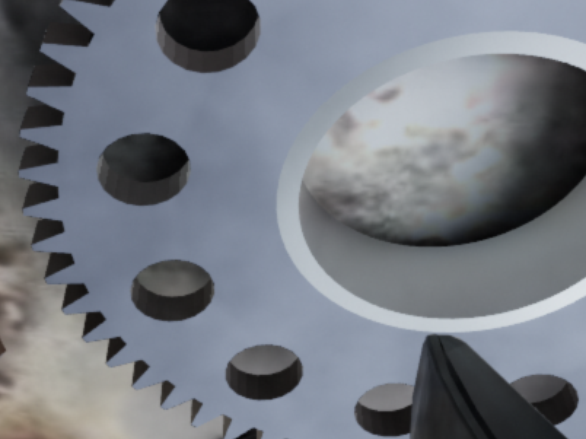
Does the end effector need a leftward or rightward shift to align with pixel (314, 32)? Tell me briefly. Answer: Easy: right.
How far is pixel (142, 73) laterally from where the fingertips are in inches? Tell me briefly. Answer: For pixel (142, 73): 0.1 inches left.
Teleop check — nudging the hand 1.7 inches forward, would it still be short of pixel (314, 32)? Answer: No
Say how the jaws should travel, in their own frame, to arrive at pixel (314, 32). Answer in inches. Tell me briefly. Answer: You'd move 0.7 inches right, 1.2 inches up and 1.0 inches forward.
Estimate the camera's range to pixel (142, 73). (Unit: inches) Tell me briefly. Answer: Somewhere near 4.2 inches.
